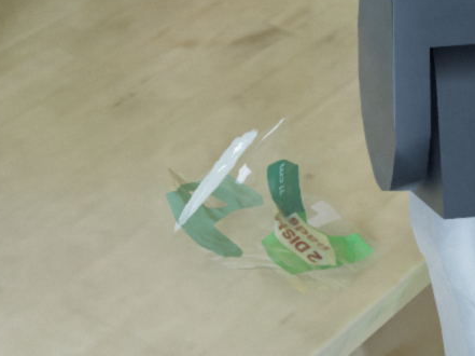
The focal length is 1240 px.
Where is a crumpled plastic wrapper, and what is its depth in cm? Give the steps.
Location: (287, 238)
Opposite edges: (217, 161), (331, 291)
Apparent size = sqrt((331 - 217)**2 + (291 - 161)**2) = 173 px
Actual size ~ 9.5 cm
Distance = focal length * actual size / apparent size = 1240 * 9.5 / 173 = 68.1 cm
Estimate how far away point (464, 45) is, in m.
0.341
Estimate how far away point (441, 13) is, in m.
0.332
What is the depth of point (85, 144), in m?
0.793
